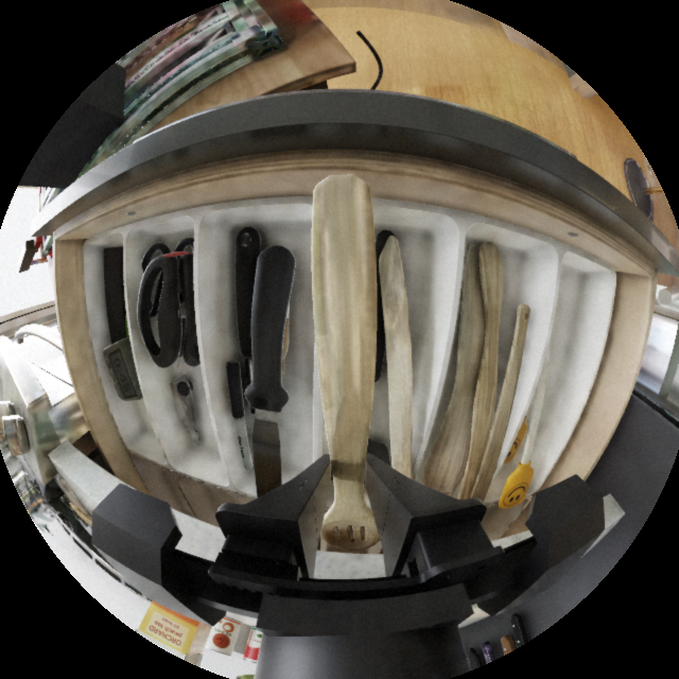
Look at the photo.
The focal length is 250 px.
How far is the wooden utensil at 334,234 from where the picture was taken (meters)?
0.077 m.
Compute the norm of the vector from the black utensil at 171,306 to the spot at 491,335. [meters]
0.261 m.
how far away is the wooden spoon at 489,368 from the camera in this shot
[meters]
0.177 m.
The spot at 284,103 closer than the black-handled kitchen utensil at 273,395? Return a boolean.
True
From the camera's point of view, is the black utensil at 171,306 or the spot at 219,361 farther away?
The spot at 219,361.
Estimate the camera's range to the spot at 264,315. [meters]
0.172 m.
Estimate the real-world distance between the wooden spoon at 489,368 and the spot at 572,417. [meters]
0.148 m.
